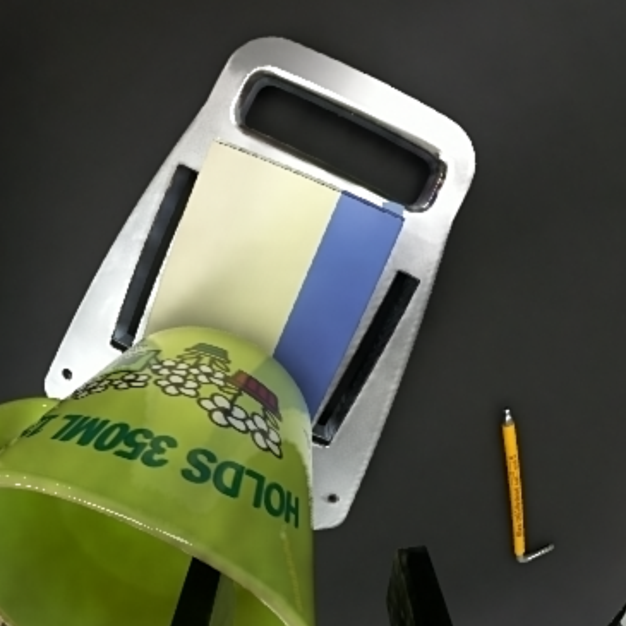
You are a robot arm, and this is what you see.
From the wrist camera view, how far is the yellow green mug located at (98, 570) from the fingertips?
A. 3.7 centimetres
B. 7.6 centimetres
B

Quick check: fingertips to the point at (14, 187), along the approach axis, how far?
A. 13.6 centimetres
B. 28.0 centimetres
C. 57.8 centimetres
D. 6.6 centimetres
A

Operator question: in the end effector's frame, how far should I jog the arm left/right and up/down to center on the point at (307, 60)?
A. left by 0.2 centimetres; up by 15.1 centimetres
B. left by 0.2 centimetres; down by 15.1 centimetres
A

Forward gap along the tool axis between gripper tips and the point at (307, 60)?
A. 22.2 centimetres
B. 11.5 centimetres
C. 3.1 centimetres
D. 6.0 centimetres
B

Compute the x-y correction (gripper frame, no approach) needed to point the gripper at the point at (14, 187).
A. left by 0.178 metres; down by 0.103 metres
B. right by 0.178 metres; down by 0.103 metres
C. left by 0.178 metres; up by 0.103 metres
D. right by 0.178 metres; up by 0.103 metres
C

